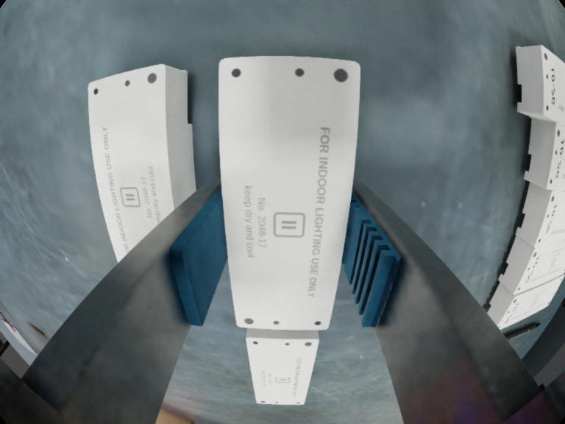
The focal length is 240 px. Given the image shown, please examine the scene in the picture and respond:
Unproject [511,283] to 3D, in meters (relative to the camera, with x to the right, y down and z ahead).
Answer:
(0.157, 0.049, 0.105)

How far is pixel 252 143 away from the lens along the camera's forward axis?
6.2 cm

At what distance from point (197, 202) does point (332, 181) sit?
0.122 ft

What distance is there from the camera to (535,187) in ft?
0.284

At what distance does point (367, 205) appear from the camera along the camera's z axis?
61 mm

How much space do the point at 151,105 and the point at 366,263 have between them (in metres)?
0.080

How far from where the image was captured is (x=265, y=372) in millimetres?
123

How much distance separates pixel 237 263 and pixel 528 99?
15.9 cm

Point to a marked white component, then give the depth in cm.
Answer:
(529, 301), 10.7 cm

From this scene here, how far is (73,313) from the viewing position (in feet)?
0.071

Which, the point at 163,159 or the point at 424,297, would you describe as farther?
the point at 163,159

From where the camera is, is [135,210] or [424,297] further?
[135,210]

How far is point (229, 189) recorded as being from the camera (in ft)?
0.219

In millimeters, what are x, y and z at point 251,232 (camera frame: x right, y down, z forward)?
(-9, 6, 72)

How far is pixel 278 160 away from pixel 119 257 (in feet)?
0.284

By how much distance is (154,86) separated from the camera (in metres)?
0.064

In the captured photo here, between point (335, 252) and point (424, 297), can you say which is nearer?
point (424, 297)

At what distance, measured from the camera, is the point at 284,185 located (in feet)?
0.216
